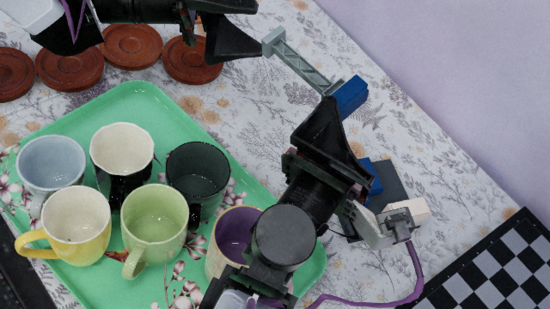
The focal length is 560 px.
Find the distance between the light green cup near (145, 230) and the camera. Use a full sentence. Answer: From the viewpoint of this photo, the light green cup near (145, 230) is 806 mm away.
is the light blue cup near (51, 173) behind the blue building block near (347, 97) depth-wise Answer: yes
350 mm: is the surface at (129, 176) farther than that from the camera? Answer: yes
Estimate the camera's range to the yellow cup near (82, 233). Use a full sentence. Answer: The depth of the yellow cup near (82, 233) is 785 mm.
